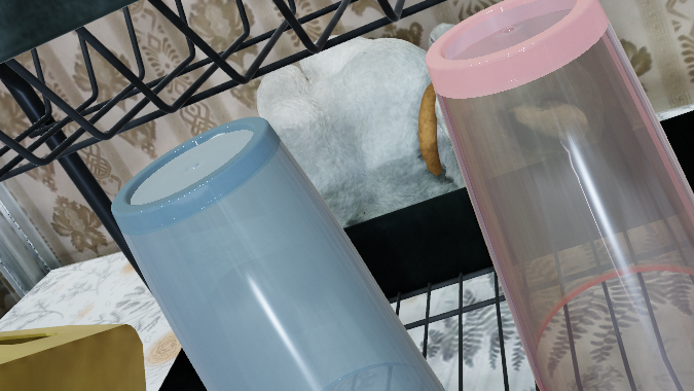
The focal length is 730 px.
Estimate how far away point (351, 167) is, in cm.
47.7
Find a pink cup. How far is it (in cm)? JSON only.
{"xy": [573, 123], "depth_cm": 22.1}
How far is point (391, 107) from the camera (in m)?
0.47
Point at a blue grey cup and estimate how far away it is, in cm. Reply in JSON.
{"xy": [264, 357], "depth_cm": 24.7}
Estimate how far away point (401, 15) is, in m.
0.20
